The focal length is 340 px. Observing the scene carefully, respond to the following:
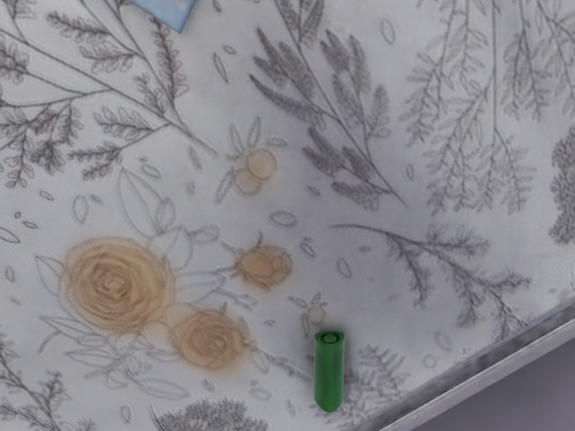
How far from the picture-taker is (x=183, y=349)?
0.465 feet

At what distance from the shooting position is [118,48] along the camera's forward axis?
0.380 feet

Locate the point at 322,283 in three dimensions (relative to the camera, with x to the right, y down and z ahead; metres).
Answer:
(0.015, 0.027, 0.132)

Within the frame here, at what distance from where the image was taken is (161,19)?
11.1 centimetres

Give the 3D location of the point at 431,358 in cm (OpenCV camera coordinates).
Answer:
(6.4, 6.3, 13.8)

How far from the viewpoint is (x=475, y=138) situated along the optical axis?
115 millimetres

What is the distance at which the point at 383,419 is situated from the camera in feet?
0.57

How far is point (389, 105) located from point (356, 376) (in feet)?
0.37

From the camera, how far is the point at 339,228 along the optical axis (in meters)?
0.13

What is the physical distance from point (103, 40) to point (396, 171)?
0.10m

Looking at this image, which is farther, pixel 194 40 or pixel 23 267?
pixel 23 267

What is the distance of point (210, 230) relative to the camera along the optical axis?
0.423 feet

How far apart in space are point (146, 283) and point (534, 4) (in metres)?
0.17

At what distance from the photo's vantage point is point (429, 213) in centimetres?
12.3

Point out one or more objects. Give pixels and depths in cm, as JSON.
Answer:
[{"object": "green pen cap", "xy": [322, 390], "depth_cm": 13.2}]

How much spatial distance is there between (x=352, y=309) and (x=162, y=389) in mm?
87

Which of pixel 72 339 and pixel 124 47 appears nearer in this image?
pixel 124 47
